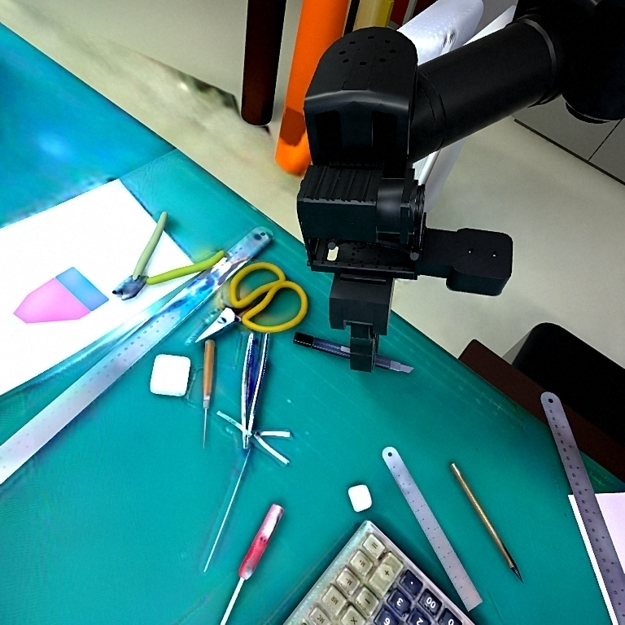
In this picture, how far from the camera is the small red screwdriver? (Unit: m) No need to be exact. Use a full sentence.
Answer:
Seen from the camera, the small red screwdriver lies at a depth of 0.45 metres.
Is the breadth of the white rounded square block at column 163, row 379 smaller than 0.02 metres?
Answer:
Nope
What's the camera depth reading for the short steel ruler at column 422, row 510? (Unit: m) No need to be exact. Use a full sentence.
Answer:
From the viewpoint of this photo, the short steel ruler at column 422, row 510 is 0.50 metres away.
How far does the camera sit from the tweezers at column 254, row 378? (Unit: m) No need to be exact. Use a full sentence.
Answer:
The tweezers at column 254, row 378 has a depth from the camera of 0.55 metres.
